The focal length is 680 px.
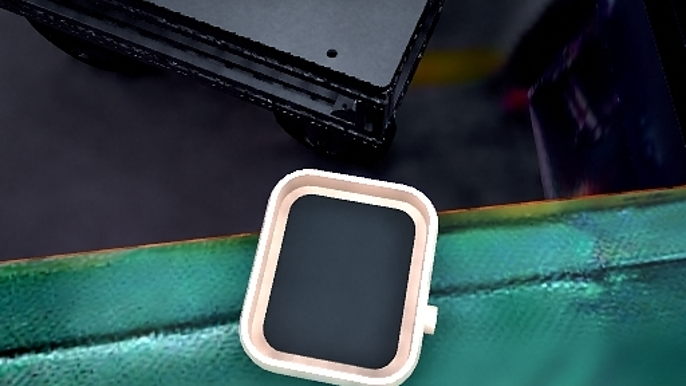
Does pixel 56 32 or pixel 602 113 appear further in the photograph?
pixel 56 32

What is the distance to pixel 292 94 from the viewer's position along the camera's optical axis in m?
0.714

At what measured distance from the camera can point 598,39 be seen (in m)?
0.783

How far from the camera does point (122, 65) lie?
101.2 centimetres

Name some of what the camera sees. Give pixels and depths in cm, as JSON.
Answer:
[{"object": "rose gold watch case", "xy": [322, 232], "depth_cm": 15.3}]

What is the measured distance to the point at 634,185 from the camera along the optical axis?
0.708m

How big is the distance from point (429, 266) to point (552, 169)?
86.8 centimetres

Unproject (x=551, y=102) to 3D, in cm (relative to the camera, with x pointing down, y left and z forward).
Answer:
(-12.7, -29.2, 95.7)

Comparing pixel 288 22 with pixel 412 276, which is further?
pixel 288 22

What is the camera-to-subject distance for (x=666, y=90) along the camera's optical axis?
24.87 inches

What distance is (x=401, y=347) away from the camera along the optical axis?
145 mm

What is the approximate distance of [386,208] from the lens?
0.508 feet

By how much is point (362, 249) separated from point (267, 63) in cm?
53.0

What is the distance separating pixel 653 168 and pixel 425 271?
1.955ft

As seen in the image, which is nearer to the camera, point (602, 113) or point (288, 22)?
point (288, 22)

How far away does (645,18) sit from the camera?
0.667 m

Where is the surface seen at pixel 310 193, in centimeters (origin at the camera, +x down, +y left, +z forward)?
(0.0, 0.8, 15.8)

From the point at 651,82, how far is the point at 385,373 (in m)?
0.610
